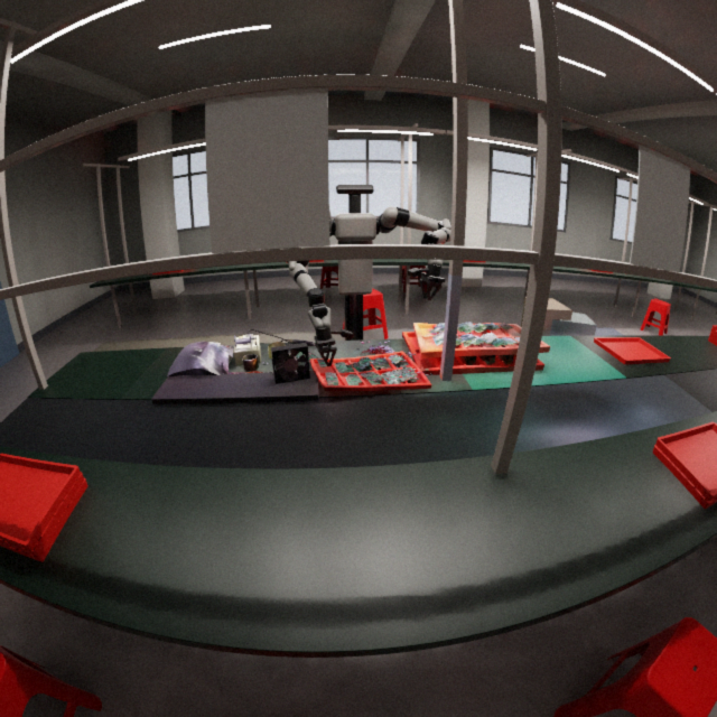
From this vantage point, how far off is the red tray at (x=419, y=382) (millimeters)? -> 1299 mm
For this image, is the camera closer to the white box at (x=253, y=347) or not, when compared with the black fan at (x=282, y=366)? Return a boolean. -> false
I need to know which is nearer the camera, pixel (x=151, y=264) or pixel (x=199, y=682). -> pixel (x=151, y=264)
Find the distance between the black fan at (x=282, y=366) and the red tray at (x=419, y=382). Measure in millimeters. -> 498 mm
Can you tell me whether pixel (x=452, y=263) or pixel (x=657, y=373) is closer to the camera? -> pixel (x=452, y=263)
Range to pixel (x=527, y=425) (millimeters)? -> 1051 mm
